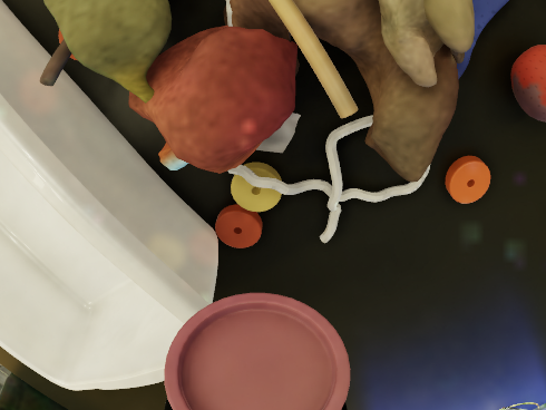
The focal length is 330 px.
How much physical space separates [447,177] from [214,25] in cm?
18.6

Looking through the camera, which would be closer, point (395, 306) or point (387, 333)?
point (395, 306)

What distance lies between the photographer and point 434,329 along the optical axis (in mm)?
318

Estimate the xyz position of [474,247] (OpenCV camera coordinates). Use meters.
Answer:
(0.179, 0.037, 0.252)

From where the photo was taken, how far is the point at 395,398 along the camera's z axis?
42.4 centimetres

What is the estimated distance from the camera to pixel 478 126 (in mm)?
194

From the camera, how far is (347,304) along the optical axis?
0.30 meters

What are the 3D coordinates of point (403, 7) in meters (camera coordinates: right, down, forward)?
(0.049, -0.071, 0.098)

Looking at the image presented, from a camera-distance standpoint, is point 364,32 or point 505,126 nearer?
point 364,32

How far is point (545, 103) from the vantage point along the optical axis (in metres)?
0.14

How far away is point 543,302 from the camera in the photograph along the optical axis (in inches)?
11.49

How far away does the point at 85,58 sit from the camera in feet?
0.38

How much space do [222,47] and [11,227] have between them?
1.049 ft

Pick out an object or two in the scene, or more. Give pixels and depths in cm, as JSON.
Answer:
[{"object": "red ball", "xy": [543, 100], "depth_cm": 14.0}, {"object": "thin wooden stick", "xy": [341, 100], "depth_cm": 11.8}]

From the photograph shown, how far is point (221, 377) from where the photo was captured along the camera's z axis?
0.08m

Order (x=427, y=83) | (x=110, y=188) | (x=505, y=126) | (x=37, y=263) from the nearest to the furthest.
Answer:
1. (x=427, y=83)
2. (x=110, y=188)
3. (x=505, y=126)
4. (x=37, y=263)

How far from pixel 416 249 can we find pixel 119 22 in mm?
260

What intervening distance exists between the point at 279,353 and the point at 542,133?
0.25m
